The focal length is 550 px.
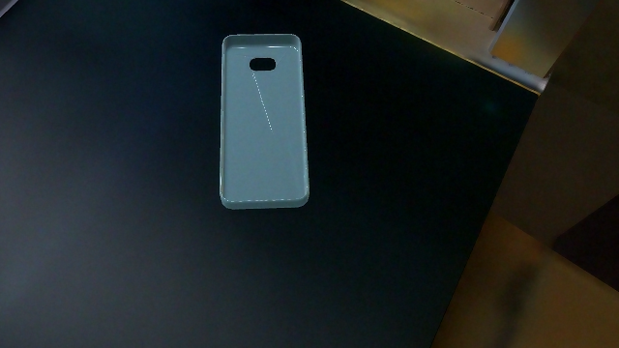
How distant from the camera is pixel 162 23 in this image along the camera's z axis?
1.425ft

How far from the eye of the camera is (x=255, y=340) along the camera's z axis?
0.336 meters

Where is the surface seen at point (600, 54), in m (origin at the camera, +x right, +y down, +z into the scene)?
(0.736, -0.302, 1.398)

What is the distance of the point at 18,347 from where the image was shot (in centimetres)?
32.9

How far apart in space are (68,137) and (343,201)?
0.652ft

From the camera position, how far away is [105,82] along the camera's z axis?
409 mm

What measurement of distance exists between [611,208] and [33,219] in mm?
927

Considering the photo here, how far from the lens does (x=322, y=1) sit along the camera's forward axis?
451 mm

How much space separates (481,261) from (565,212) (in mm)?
840

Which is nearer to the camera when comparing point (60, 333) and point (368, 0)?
point (60, 333)

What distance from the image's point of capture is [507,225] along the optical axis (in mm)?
492

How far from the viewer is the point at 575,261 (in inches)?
39.09

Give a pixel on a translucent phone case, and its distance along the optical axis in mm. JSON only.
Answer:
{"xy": [272, 172], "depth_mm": 383}

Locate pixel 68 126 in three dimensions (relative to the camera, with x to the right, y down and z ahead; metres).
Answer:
(-0.172, -0.034, 0.393)

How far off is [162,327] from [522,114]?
0.295 m

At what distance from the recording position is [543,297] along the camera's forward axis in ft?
1.534

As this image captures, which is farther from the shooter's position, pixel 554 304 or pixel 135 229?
pixel 554 304

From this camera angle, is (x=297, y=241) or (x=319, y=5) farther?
(x=319, y=5)
